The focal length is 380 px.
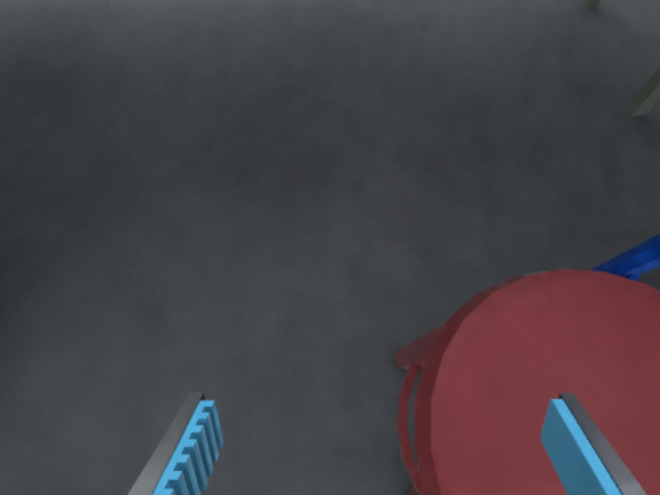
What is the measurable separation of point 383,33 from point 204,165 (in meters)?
0.630

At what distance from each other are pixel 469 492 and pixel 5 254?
3.485 feet

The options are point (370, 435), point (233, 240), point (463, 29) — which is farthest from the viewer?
point (463, 29)

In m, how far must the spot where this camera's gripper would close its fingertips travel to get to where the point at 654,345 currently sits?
0.316

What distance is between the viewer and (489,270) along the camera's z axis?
77.9cm

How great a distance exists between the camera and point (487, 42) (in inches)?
40.60

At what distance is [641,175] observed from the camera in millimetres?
825

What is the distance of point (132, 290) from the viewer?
85.3 cm

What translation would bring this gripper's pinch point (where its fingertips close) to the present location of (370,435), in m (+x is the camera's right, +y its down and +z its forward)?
(0.061, 0.295, 0.581)

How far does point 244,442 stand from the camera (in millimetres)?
709

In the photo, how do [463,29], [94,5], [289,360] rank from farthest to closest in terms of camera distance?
[94,5]
[463,29]
[289,360]

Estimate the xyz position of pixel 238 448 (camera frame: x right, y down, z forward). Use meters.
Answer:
(-0.162, 0.364, 0.707)

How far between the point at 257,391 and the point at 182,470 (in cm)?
69.6

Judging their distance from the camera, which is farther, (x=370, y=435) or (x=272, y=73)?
(x=272, y=73)

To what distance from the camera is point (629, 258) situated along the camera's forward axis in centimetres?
55.1

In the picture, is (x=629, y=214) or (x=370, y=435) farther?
(x=629, y=214)

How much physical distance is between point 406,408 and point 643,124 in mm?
925

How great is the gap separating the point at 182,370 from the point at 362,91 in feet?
2.597

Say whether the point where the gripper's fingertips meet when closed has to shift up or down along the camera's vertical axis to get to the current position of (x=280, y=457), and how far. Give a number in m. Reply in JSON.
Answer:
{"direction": "down", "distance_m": 0.329}

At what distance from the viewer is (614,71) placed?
0.949 m

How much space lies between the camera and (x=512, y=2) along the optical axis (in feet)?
3.556

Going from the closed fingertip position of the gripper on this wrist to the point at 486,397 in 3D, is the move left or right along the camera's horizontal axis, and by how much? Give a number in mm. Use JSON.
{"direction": "right", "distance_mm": 110}

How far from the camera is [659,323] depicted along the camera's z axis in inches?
11.68

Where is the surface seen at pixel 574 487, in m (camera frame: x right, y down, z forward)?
(0.059, 0.058, 0.086)

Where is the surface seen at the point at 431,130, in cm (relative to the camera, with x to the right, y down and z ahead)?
(25.7, -29.6, 93.5)

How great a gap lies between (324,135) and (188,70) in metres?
0.453
